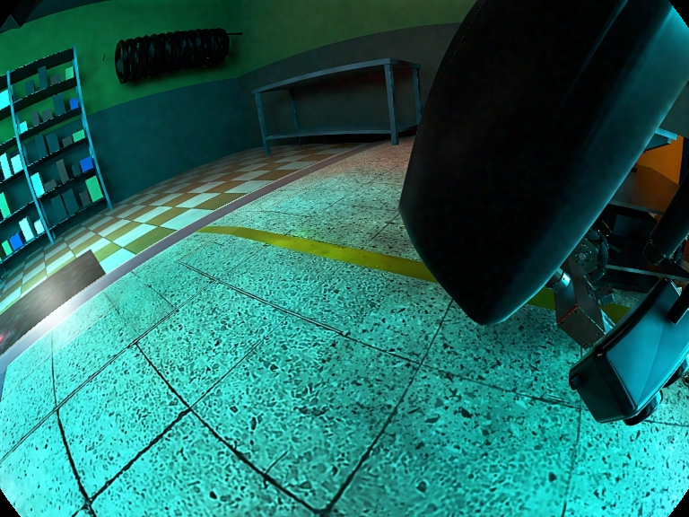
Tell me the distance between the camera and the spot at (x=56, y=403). 14.9 inches
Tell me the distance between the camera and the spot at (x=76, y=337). 23.2 inches
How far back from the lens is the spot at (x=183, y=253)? 39.4 inches
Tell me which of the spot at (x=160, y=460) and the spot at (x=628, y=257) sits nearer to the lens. The spot at (x=160, y=460)
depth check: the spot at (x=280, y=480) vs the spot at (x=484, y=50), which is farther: The spot at (x=280, y=480)
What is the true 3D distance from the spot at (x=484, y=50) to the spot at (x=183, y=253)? 45.2 inches
